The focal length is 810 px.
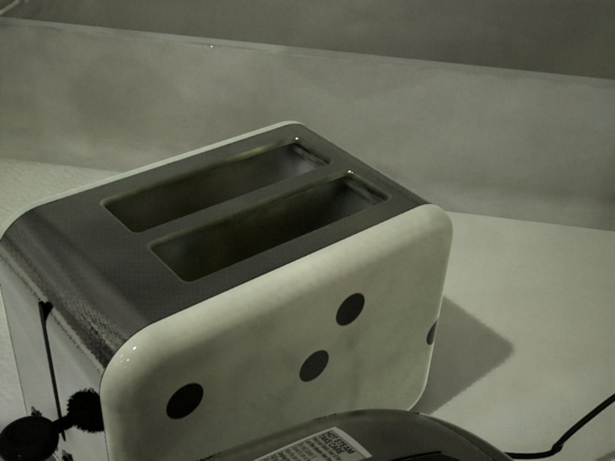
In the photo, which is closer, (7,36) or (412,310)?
(412,310)

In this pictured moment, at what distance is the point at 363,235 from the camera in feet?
1.492

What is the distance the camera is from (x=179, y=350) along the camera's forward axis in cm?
38.8

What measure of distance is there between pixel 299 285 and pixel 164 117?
0.441 metres

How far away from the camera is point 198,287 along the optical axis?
0.410 meters

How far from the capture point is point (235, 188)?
0.539 metres

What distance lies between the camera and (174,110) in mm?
812

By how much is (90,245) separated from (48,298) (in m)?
0.036

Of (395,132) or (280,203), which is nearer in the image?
(280,203)

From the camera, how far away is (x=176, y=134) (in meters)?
0.828

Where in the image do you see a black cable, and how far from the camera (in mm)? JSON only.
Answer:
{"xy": [556, 445], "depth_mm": 513}

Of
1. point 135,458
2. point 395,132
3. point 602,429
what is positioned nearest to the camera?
point 135,458

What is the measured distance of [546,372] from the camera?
25.34 inches

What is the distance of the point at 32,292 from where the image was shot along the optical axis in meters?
0.432

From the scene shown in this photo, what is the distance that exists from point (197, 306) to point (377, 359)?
15.6 centimetres

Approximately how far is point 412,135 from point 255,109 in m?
0.156

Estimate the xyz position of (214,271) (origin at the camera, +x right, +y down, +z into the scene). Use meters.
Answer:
(-0.056, 0.024, 0.485)

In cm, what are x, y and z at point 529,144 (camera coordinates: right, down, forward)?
(21.3, -8.2, 77.5)
